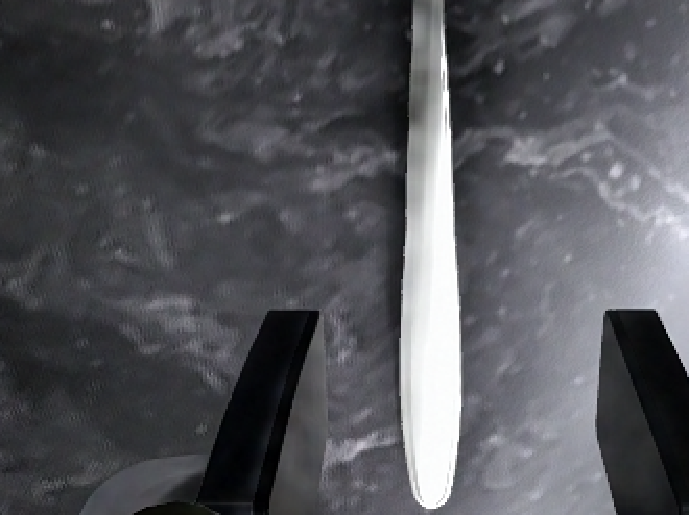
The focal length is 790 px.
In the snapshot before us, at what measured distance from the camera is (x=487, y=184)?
14.9 cm

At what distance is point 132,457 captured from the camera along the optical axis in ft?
0.610

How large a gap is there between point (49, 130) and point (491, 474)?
0.117 metres

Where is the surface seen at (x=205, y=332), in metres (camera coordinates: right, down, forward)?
(-0.028, 0.015, 0.170)

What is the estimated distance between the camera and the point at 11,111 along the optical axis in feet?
0.502

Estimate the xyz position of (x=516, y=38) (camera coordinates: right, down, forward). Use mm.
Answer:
(31, -39, 136)

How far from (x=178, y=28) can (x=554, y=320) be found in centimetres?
9.3

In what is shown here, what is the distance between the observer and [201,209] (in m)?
0.158

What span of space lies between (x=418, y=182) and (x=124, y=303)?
0.068m

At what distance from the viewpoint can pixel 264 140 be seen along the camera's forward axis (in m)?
0.150

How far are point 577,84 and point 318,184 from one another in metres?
0.053

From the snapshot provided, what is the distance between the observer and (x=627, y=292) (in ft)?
0.512

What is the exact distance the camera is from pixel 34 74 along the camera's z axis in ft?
0.490

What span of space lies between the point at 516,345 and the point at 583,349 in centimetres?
1.4

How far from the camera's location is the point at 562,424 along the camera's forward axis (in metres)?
0.171

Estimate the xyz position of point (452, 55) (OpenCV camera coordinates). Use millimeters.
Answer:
(19, -37, 139)

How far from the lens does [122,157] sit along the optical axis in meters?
0.155
